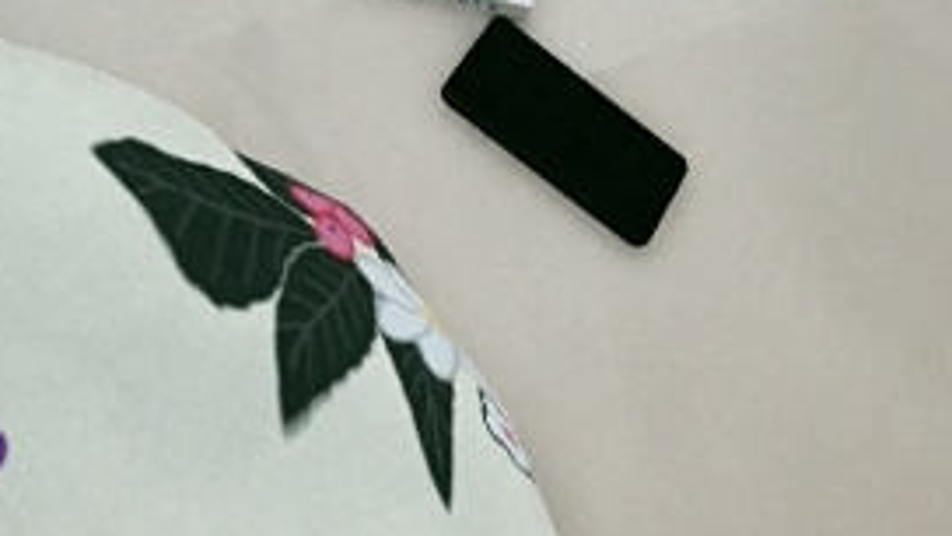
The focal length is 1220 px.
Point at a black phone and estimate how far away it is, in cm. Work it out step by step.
Position in the image: (540, 103)
Opposite edges: (465, 53), (668, 209)
Size in pixels = √((668 − 465)² + (209 − 53)²) = 256 px
Actual size ≈ 15.2 cm
Depth = focal length × actual size / size in pixels = 1220 × 15.2 / 256 = 72.4 cm
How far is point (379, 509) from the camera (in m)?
0.530
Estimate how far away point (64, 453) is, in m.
0.476
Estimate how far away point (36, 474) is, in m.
0.468
